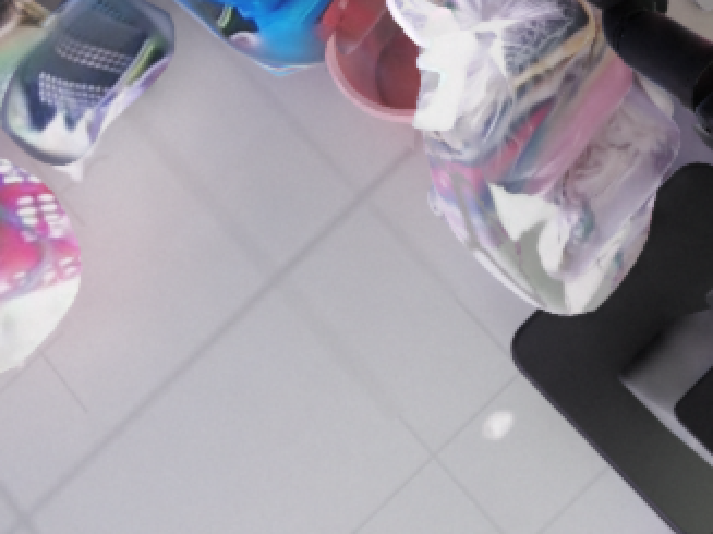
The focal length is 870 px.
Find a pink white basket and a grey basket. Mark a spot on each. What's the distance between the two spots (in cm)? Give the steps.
Pink white basket: at (22, 234), depth ≈ 210.3 cm
Grey basket: at (53, 110), depth ≈ 215.3 cm
Difference across the image ≈ 31.0 cm
Depth difference = 215.3 - 210.3 = 5.0 cm
Distance = sqrt(difference across the image^2 + depth difference^2) = sqrt(31.0^2 + 5.0^2) = 31.4 cm
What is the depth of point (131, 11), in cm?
220.0
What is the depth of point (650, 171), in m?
1.67
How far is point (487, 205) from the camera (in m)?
1.44
